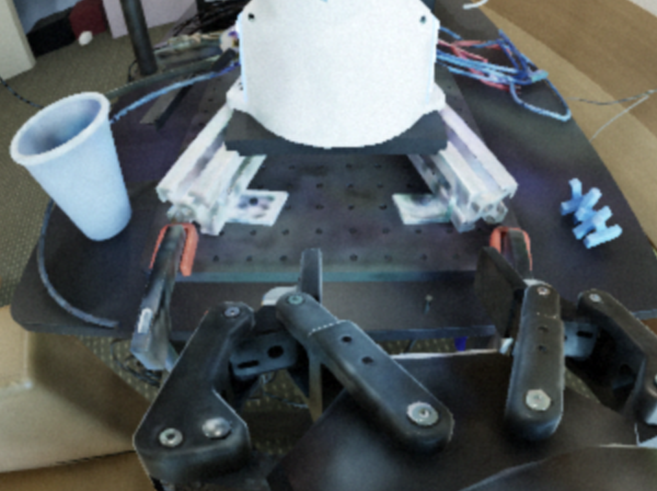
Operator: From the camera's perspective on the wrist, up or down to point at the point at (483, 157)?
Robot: Up.
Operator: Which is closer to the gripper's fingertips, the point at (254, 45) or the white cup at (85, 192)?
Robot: The point at (254, 45).
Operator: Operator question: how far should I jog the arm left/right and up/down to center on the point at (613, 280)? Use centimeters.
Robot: 21.8 centimetres right, 6.7 centimetres down.
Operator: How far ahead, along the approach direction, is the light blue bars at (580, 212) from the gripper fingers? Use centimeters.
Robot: 13.7 centimetres.
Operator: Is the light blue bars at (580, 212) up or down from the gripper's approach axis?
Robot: Down.
